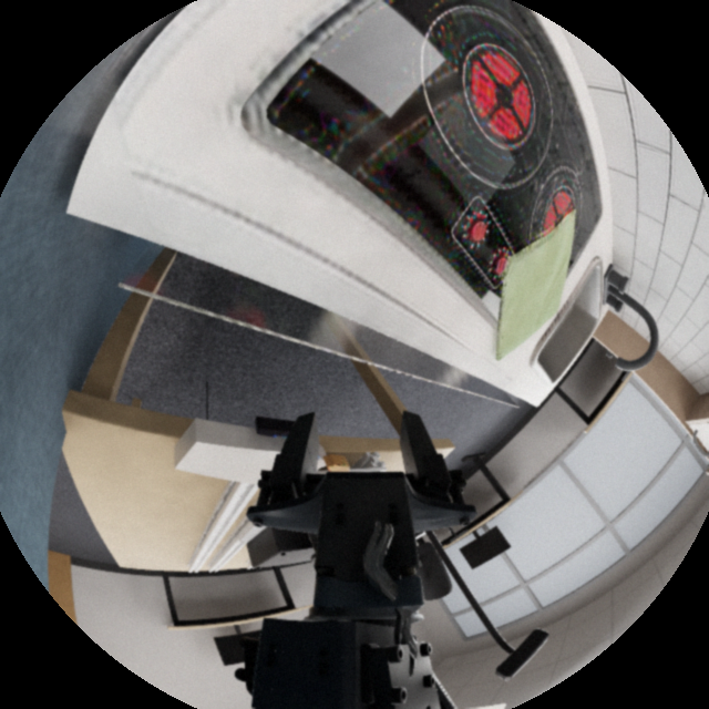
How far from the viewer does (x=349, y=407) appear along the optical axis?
1.09 meters

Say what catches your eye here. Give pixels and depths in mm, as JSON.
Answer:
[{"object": "green cloth", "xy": [521, 308], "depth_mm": 185}]

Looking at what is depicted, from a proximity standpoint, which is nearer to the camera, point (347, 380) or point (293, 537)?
point (293, 537)

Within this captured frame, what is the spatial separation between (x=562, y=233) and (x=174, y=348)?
2.643 ft

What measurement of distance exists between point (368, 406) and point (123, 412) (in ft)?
3.43

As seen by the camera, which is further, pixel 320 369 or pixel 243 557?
pixel 320 369

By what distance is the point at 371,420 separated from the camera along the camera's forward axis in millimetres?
1231

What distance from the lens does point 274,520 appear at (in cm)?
9.6

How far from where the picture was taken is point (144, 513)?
0.644 ft

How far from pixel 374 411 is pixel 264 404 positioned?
519 millimetres

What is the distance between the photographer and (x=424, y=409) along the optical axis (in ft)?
4.58

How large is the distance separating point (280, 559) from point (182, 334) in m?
0.59

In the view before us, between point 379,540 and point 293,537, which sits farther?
point 293,537

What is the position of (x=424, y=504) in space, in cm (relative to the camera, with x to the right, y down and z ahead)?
(2.7, 5.8, 9.0)

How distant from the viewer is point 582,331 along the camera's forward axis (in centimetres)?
38.4

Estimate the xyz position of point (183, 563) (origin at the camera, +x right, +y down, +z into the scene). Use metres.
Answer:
(-0.346, 0.423, 0.343)

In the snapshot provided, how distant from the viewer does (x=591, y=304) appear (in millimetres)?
327

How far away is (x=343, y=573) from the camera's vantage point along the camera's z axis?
0.168 ft
